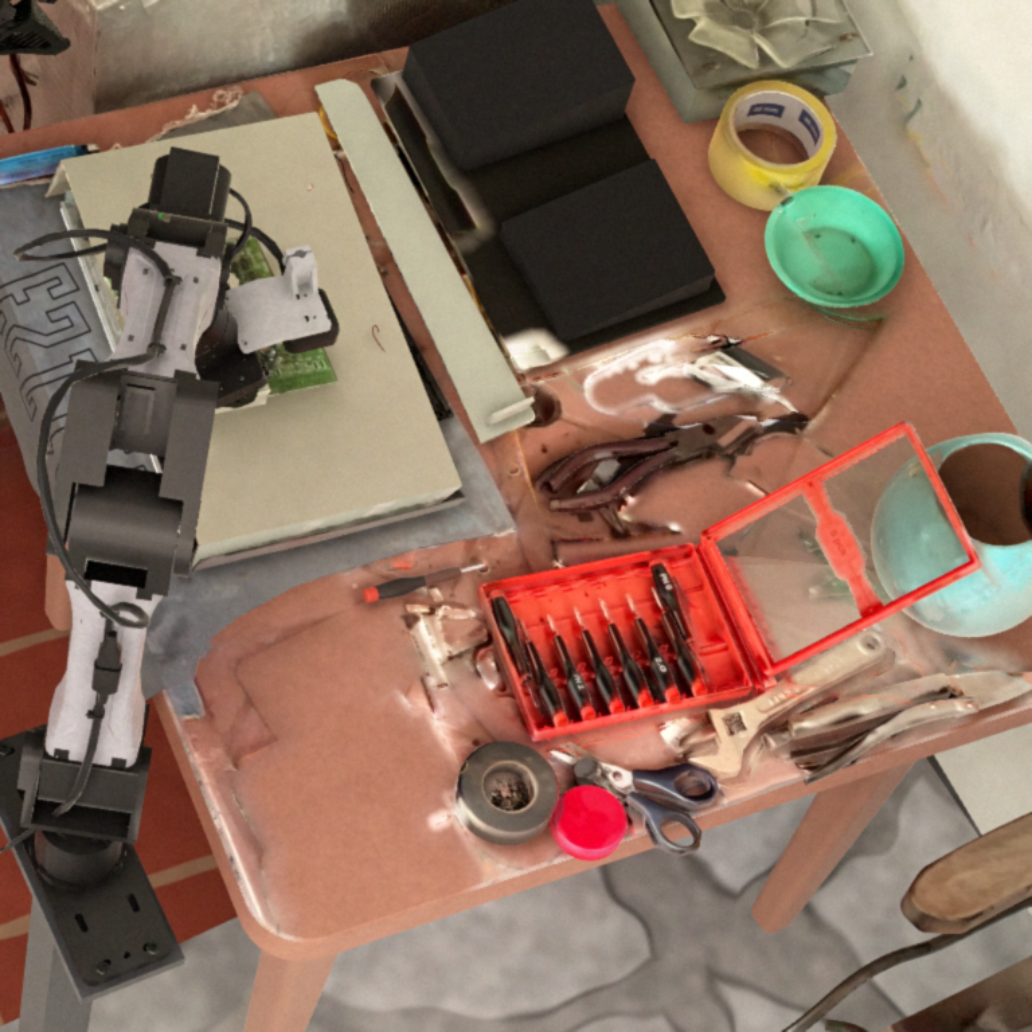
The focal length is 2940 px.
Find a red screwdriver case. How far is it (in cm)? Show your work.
Pixel: (888, 500)
Edges: (725, 615), (947, 494)
Span in the image = √((947 - 725)² + (615 - 494)²) = 253 px
Real span ≈ 20.1 cm
Depth = focal length × real span / span in the image = 2940 × 20.1 / 253 = 233.6 cm
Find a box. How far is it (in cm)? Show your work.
Pixel: (578, 75)
Edges: (426, 117), (613, 41)
Span in the image = √((613 - 426)² + (117 - 41)²) = 202 px
Real span ≈ 17.6 cm
Depth = focal length × real span / span in the image = 2940 × 17.6 / 202 = 256.2 cm
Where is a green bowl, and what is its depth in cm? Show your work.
Pixel: (851, 233)
Edges: (765, 246), (902, 246)
Span in the image = 902 - 765 = 137 px
Real span ≈ 12.2 cm
Depth = focal length × real span / span in the image = 2940 × 12.2 / 137 = 261.8 cm
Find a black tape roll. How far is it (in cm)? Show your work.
Pixel: (519, 824)
Edges: (459, 770), (552, 816)
Span in the image = √((552 - 459)² + (816 - 770)²) = 104 px
Real span ≈ 7.8 cm
Depth = focal length × real span / span in the image = 2940 × 7.8 / 104 = 220.5 cm
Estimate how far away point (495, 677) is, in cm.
229.0
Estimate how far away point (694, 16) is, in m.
2.58
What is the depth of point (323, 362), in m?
2.32
